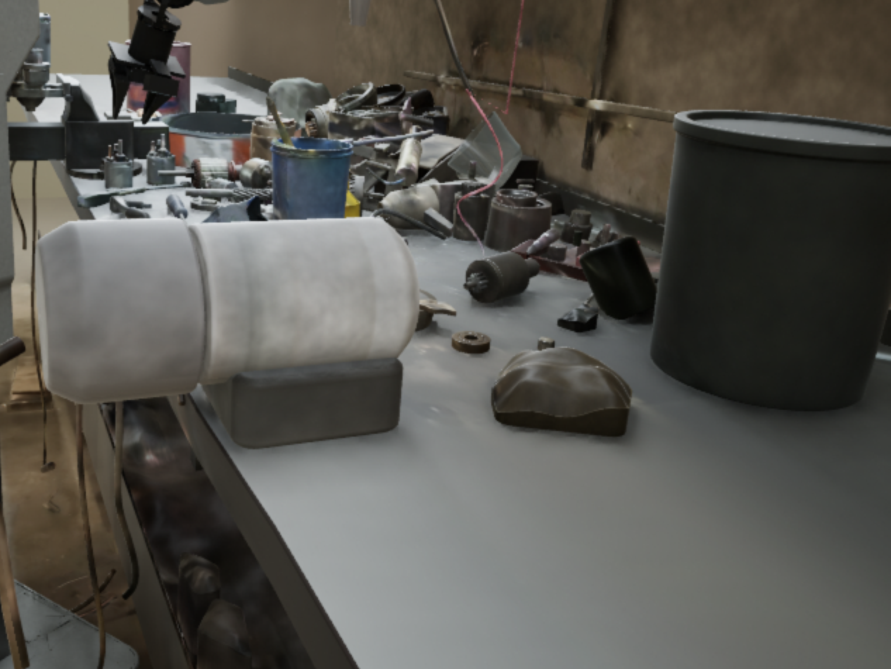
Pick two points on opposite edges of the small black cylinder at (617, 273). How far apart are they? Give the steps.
Physical span ≈ 9.1 cm
Endpoints: (605, 243), (634, 315)
Apparent span = sqrt((634 - 605)^2 + (315 - 243)^2) = 78 px
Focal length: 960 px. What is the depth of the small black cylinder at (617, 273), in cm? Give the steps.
Distance from the camera = focal length * physical span / apparent span = 960 * 9.1 / 78 = 112.0 cm
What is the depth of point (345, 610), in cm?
58.0
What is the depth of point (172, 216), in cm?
150.7
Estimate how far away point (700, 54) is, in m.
1.37
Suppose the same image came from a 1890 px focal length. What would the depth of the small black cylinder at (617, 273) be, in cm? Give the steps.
Distance from the camera = focal length * physical span / apparent span = 1890 * 9.1 / 78 = 220.5 cm
